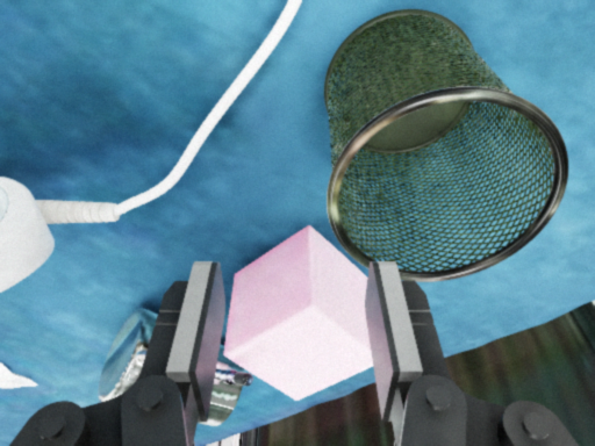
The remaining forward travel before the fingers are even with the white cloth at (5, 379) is 14.1 centimeters.
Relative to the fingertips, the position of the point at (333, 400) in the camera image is lower.
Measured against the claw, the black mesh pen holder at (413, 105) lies right.
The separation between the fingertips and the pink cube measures 12.9 centimeters.
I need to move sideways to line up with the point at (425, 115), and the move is 7.0 centimeters right.
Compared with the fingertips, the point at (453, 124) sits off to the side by 8.6 centimeters right.
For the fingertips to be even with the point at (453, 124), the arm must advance 14.5 centimeters.
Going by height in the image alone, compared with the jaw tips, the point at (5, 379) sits lower.
